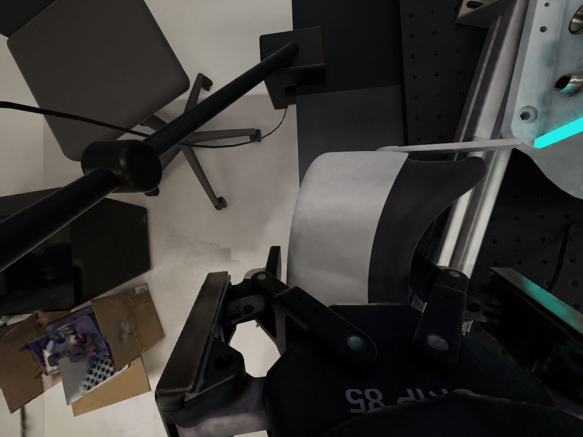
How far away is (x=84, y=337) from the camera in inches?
35.65

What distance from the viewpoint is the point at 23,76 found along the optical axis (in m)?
0.619

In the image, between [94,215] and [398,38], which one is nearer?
[398,38]

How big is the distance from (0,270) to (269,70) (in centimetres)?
24.4

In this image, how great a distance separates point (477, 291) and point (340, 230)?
0.072 meters

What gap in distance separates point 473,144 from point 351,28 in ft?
0.851

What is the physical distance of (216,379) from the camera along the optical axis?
62 millimetres

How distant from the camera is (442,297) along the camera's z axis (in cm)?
8.8

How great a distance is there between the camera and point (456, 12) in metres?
0.260

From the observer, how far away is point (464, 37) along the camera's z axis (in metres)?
0.259

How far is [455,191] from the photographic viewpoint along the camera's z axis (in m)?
0.122

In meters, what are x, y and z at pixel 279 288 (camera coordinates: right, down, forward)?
(-0.005, 0.033, 0.103)

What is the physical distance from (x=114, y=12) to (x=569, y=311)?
3.169ft

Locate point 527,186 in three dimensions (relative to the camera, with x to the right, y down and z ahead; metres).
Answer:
(0.271, -0.037, 0.250)

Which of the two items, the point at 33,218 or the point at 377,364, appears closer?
the point at 377,364

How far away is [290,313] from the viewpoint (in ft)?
0.283

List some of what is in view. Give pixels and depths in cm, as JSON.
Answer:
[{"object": "headset", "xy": [347, 202], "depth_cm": 12.6}, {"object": "checkered board", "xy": [98, 371], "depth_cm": 88.8}]

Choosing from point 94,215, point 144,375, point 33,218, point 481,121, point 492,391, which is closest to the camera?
point 492,391
